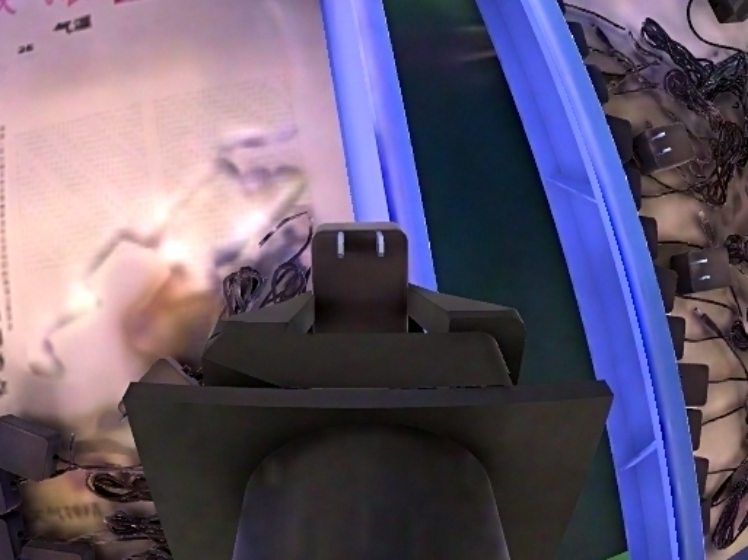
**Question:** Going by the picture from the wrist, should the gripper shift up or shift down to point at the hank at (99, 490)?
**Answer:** Down.

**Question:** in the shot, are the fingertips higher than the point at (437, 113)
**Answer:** Nope.

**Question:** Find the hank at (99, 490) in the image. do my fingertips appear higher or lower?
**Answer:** Higher.

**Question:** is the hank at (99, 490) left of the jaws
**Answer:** Yep.

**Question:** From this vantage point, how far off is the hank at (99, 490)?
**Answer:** 33.1 cm.

